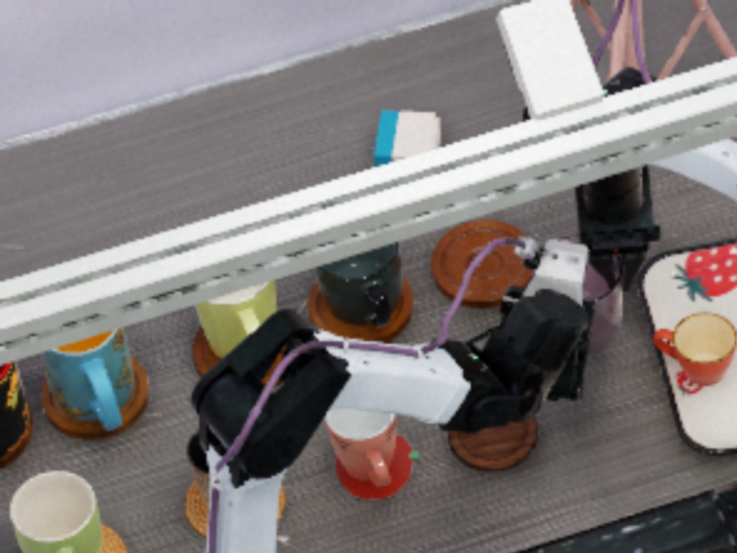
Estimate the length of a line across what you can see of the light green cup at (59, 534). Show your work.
Real size ≈ 7.9 cm
Edges: (20, 544), (101, 524)
Size in the image = √((101 − 20)² + (544 − 524)²) = 83 px
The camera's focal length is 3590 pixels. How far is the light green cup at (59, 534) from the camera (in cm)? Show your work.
Depth = focal length × real size / size in the image = 3590 × 7.9 / 83 = 341.7 cm
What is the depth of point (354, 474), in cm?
355.7
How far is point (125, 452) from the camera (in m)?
3.603
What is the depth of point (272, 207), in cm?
250.3
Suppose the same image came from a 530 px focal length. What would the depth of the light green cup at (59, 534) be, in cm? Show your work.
Depth = focal length × real size / size in the image = 530 × 7.9 / 83 = 50.4 cm
